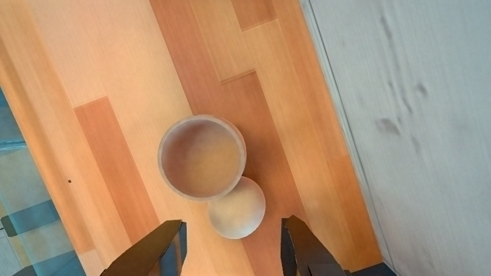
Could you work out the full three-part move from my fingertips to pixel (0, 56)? Left: 7.4 inches, up: 4.2 inches, forward: 2.6 inches.
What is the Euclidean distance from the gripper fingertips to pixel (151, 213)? 3.5 inches.
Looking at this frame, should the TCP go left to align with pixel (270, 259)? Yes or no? No.
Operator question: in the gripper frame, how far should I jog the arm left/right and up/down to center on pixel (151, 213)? Left: 2.9 inches, down: 0.9 inches.
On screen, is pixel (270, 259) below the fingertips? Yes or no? Yes.
